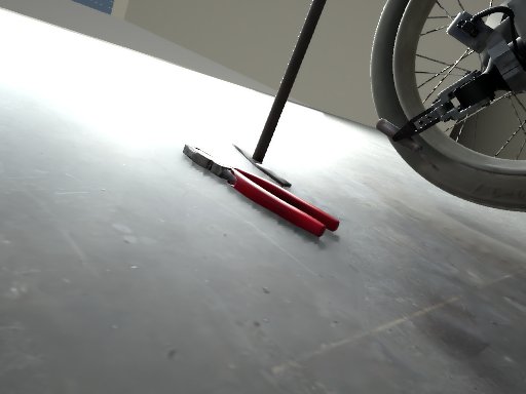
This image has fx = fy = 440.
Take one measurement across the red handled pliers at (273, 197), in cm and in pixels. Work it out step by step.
Physical span ≈ 22.7 cm
Opposite edges: (183, 147), (333, 231)
Apparent span = √((333 − 183)² + (231 − 147)²) = 172 px
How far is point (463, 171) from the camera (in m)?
0.748
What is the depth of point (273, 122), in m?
0.680
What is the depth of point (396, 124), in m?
0.824
